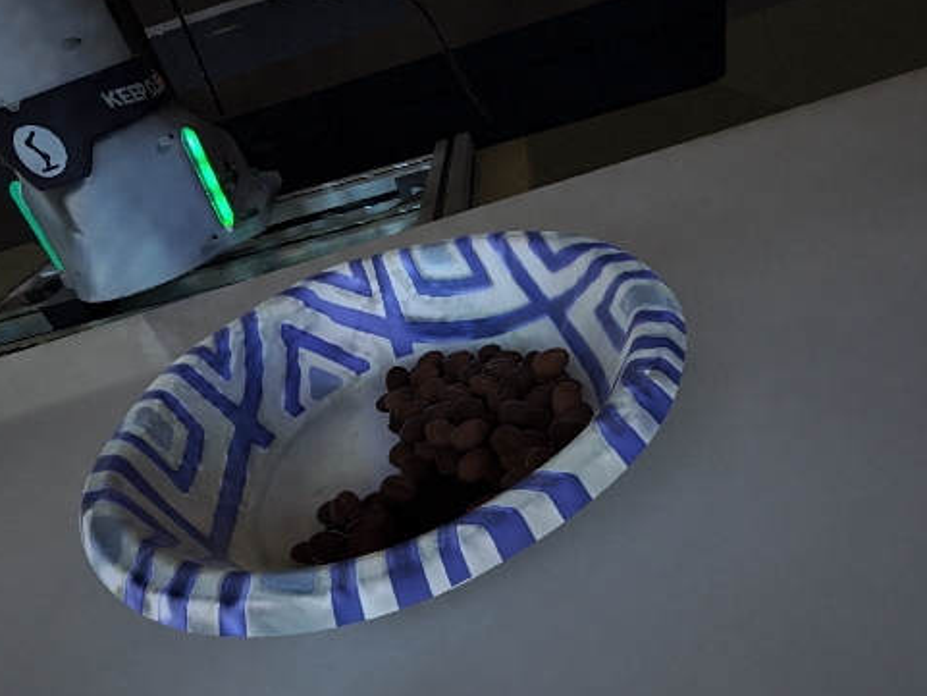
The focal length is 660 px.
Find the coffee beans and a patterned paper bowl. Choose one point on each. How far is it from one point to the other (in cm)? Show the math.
Coffee beans: pixel (401, 490), depth ≈ 17.5 cm
Patterned paper bowl: pixel (157, 496), depth ≈ 16.1 cm
Gap in the image plane ≈ 5.8 cm
Depth gap = 17.5 - 16.1 = 1.4 cm
Straight-line distance = √(gap in the image plane² + depth gap²) = √(5.8² + 1.4²) = 6.0 cm
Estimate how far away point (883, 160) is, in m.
0.274
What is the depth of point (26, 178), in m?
0.460
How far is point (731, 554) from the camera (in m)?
0.140
